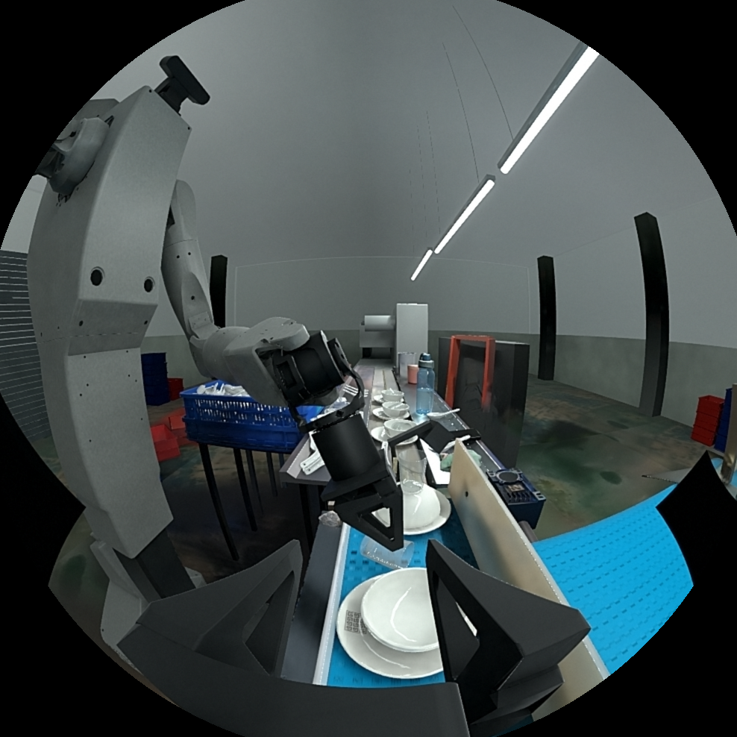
What's the z-distance of the blue water bottle located at x=427, y=377 from the camera? -> 105.2 centimeters
Relative to the camera, is point x=311, y=666 farther off than the small drinking glass located at x=416, y=472? Answer yes or no. -> No
Which is more close to camera, point x=341, y=477 or point x=502, y=426? -> Point x=341, y=477
Range to point x=409, y=526? -> 38.2 centimeters
So how far away from us is point x=627, y=522 in this picture? -> 27.3 centimeters
From this vantage point, how far off is point x=129, y=236? -> 27.4 centimeters
